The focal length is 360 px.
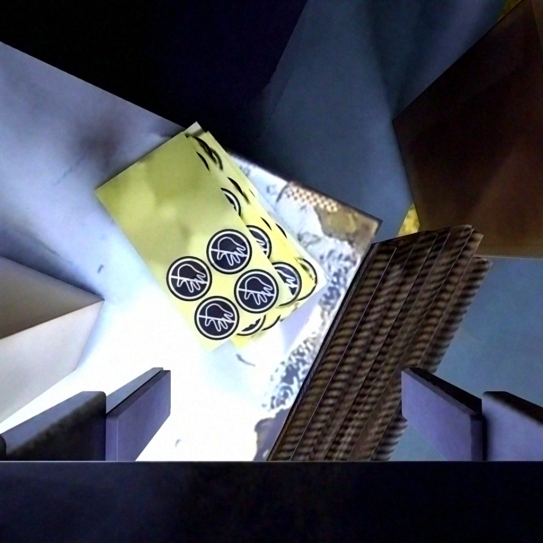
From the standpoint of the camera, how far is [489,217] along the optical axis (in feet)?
2.470

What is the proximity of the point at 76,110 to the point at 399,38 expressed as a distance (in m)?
1.046

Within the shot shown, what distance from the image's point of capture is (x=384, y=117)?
41.00 inches

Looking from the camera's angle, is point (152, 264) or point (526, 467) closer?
point (526, 467)

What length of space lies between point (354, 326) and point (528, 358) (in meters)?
1.112

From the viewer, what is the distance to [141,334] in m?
0.320

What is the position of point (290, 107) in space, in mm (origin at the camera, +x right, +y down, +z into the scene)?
(56, -473, 1026)

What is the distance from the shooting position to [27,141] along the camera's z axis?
30.2 centimetres

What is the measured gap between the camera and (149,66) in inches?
24.12

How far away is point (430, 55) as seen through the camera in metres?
1.034

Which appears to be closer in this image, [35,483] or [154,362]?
[35,483]

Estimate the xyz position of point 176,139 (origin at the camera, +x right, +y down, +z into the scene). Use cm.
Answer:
(-8.0, -11.2, 30.1)

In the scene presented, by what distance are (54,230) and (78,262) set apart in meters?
0.034

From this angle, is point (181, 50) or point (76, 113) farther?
point (181, 50)

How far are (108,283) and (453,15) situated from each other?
1234 millimetres

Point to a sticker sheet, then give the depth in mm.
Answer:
(268, 239), 314 mm

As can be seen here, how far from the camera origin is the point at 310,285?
1.049 feet

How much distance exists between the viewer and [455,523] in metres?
0.030
